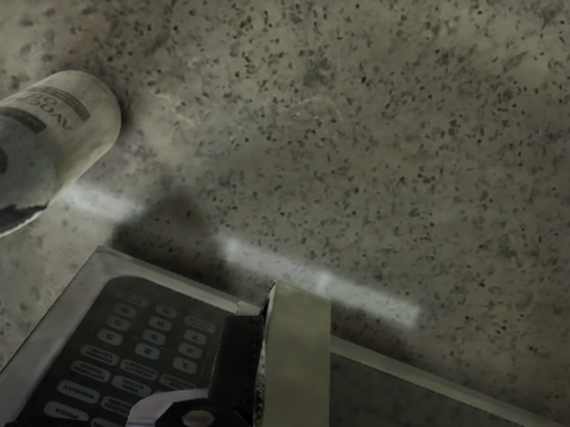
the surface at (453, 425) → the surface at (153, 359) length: 167 mm
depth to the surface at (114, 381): 369 mm
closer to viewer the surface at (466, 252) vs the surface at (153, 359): the surface at (153, 359)
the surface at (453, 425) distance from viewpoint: 450 mm
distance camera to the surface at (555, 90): 469 mm
